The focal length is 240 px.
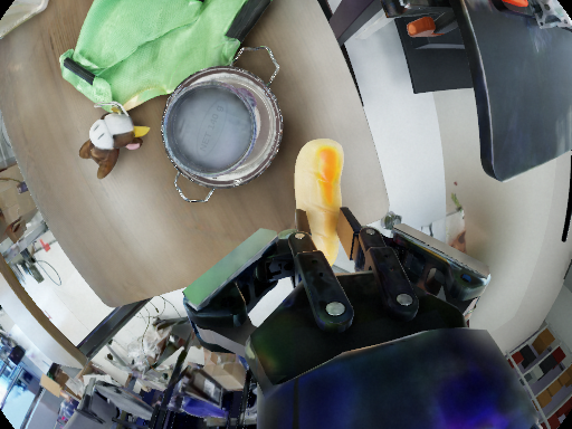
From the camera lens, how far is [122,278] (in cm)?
27.3

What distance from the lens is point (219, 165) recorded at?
16.5 centimetres

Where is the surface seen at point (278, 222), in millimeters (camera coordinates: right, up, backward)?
(-7, -8, -241)

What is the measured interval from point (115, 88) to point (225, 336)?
9.51 inches

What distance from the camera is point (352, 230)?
135 mm

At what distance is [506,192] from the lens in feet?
3.273

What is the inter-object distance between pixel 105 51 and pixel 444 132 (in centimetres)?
116.5

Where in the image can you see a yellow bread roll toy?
(313, 180)

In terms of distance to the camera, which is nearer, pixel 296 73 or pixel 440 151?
pixel 296 73

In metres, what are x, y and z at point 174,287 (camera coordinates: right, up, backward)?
(-0.145, -0.095, -0.278)

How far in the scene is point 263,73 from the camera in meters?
0.179

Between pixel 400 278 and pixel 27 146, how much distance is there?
436 mm

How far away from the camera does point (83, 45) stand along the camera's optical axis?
137 mm

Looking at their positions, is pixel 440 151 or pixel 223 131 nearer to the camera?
pixel 223 131

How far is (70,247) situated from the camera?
0.821 ft

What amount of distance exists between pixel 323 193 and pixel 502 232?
5.619 feet

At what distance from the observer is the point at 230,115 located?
0.492 ft

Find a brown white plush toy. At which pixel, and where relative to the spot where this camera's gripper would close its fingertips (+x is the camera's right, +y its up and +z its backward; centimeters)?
(121, 127), offset (-17.5, 8.3, 0.1)

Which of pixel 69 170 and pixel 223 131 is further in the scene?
pixel 69 170
